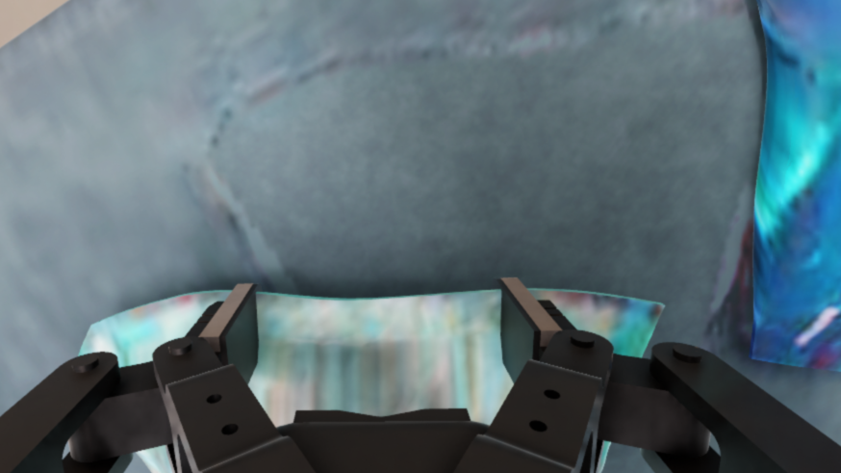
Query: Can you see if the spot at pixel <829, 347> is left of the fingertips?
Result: No.
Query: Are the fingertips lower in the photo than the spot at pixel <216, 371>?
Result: No.
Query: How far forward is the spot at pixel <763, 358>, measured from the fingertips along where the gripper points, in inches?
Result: 0.3 inches.
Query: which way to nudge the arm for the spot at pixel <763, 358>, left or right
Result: Right.
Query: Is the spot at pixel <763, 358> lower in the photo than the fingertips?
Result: Yes.
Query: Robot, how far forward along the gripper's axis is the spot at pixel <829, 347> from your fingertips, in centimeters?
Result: 0.9 centimeters.
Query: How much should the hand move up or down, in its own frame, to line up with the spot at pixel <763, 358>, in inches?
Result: Down: 0.8 inches.
